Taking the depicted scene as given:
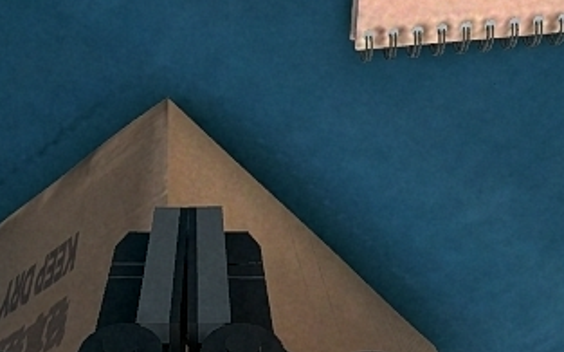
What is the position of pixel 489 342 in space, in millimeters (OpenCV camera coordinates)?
(118, 96, 413)

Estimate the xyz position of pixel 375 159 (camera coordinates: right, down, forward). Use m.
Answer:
(0.042, -0.008, 0.316)

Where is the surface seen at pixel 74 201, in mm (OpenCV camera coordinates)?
(-86, 10, 271)

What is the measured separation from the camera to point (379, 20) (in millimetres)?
261

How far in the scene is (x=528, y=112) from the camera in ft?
1.021

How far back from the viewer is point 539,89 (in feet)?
0.998

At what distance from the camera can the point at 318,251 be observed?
1.076 feet

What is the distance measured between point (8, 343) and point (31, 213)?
7.4 cm

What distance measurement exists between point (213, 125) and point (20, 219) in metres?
0.098

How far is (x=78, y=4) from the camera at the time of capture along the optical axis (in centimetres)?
24.9

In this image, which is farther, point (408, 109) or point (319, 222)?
point (319, 222)

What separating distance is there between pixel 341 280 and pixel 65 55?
16.7 cm

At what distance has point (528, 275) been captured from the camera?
0.380m

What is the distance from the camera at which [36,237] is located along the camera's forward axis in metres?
0.274

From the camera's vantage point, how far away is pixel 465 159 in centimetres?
32.3

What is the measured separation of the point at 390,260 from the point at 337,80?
115mm

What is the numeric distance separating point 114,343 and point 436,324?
1.073ft

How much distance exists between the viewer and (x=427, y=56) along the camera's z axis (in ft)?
0.938

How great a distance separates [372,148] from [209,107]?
78 mm
